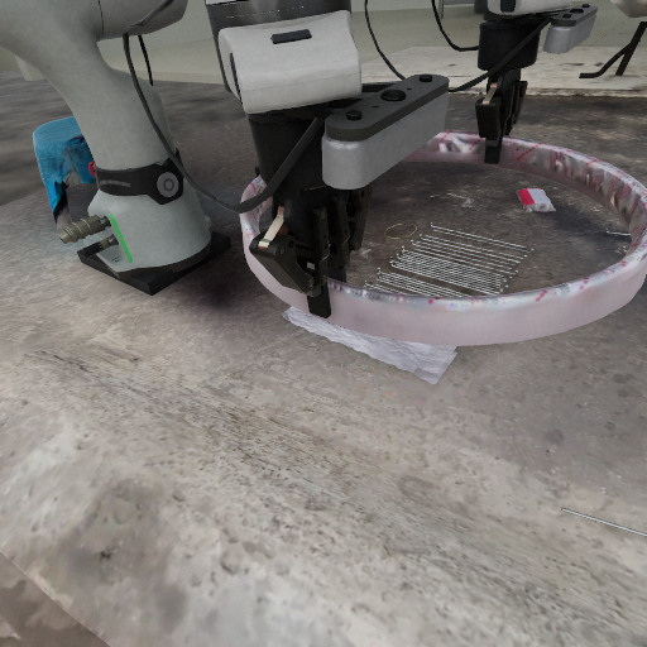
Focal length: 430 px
Question: Tell me the distance between the camera and pixel (104, 255). Roughly is fine.
Answer: roughly 26 in

Question: Pixel (396, 111) is how far from the camera? Roughly is fine.
Answer: roughly 9 in

Question: How far does pixel (90, 114) lie from the point of view of this shot? Roughly is fine.
Answer: roughly 21 in

Question: Give me the depth of pixel (61, 206). Roughly is fine.
Answer: roughly 33 in

Question: Tell me how far into the scene pixel (490, 27) sits, measured from the camera. Roughly is fine.
Answer: roughly 22 in

Question: How far are pixel (490, 27) and pixel (61, 206) from each other? Roughly is fine.
Answer: roughly 31 in

